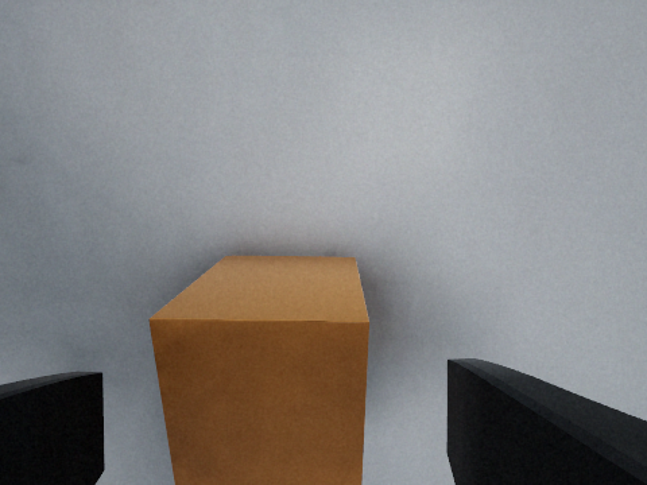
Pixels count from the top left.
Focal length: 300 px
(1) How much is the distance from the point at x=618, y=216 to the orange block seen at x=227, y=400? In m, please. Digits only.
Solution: 0.12
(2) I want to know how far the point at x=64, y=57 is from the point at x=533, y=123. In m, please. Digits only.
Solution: 0.13
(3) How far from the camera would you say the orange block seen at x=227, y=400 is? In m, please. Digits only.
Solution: 0.06
